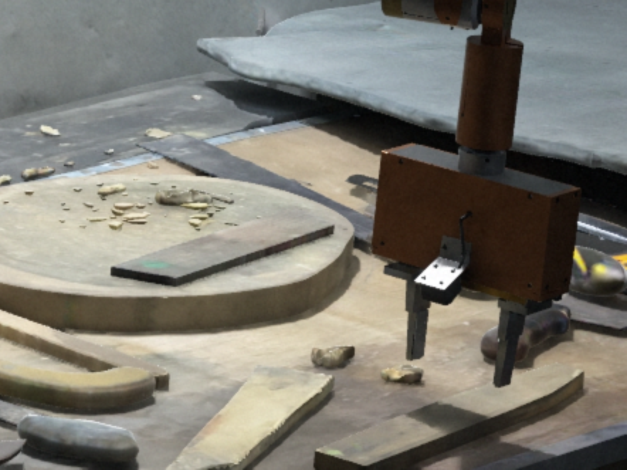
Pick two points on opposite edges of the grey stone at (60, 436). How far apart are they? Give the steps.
True size ≈ 9.2 cm
Opposite edges: (17, 431), (137, 446)
Size in pixels = √((137 - 17)² + (446 - 431)²) = 121 px
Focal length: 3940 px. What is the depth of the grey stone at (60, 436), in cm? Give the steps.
Depth = focal length · true size / size in pixels = 3940 · 9.2 / 121 = 299.6 cm
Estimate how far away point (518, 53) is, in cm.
298.0
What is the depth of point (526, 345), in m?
3.24
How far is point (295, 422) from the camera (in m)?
3.05
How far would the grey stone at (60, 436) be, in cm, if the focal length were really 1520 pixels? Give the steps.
Depth = focal length · true size / size in pixels = 1520 · 9.2 / 121 = 115.6 cm
